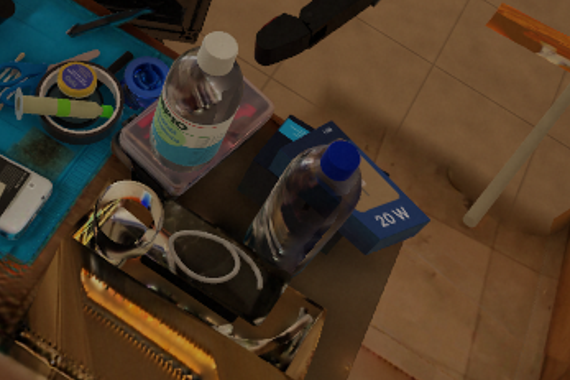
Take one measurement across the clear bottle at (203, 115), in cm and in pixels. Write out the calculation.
True span: about 7.1 cm
Edges: (159, 97), (229, 126)
Span in the image = sqrt((229 - 159)^2 + (126 - 97)^2) = 76 px
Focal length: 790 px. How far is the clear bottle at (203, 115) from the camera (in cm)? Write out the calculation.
Depth = focal length * true span / span in the image = 790 * 7.1 / 76 = 73.8 cm
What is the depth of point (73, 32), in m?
0.91
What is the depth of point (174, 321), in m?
0.69
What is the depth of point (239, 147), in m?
0.89
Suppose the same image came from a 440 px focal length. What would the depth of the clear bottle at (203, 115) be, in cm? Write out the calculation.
Depth = focal length * true span / span in the image = 440 * 7.1 / 76 = 41.1 cm
